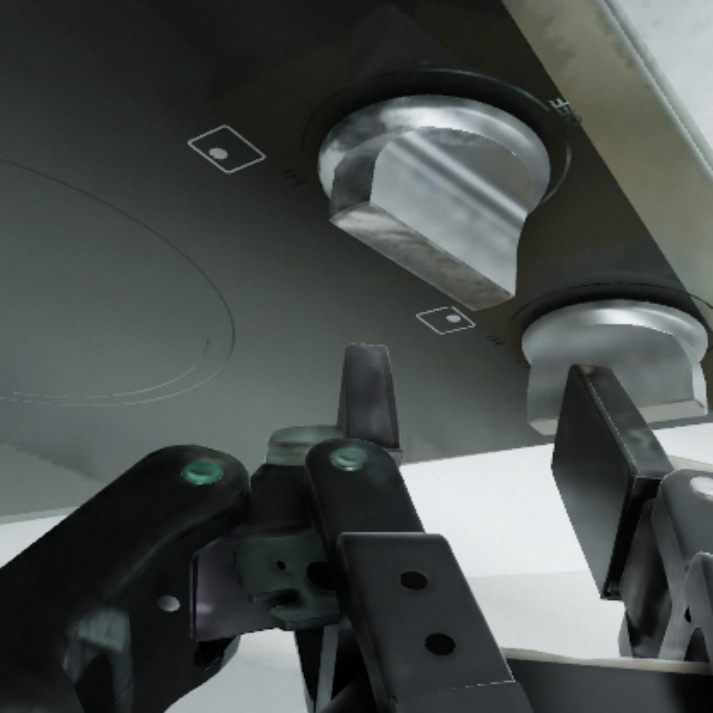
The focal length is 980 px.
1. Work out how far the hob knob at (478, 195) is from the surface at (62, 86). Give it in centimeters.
7.6 centimetres
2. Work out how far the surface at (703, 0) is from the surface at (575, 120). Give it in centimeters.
2.8 centimetres
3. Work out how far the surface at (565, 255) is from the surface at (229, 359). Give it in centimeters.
10.4 centimetres
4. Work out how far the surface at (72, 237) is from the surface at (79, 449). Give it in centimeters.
15.5 centimetres
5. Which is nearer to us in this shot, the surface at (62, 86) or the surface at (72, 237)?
the surface at (62, 86)
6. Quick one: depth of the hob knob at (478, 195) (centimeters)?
17.4 centimetres
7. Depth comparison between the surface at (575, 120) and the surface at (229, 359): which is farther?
the surface at (229, 359)
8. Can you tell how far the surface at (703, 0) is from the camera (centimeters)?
14.7 centimetres
